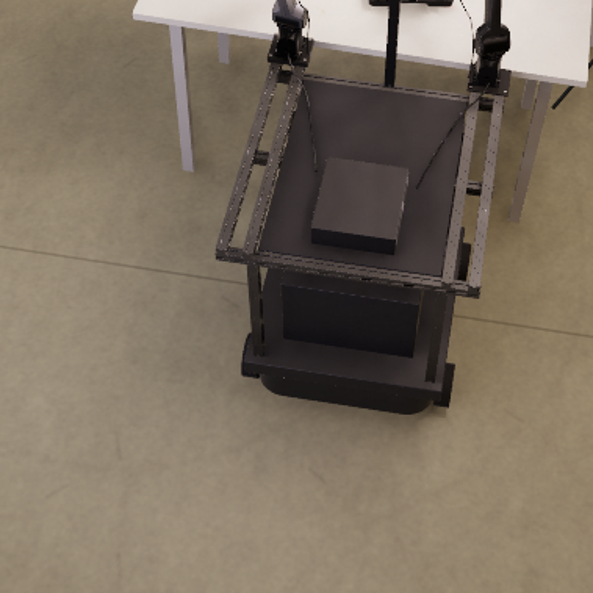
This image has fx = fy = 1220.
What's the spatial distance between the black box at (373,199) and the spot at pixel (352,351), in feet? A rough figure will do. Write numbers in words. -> Two feet
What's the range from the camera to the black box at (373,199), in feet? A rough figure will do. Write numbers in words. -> Eleven feet
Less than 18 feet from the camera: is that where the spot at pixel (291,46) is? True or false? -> True
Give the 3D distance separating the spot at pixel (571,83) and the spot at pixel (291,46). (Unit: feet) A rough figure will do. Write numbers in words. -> Three feet
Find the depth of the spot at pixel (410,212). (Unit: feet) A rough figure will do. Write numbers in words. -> Eleven feet
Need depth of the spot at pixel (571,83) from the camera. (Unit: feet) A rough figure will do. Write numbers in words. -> Twelve feet
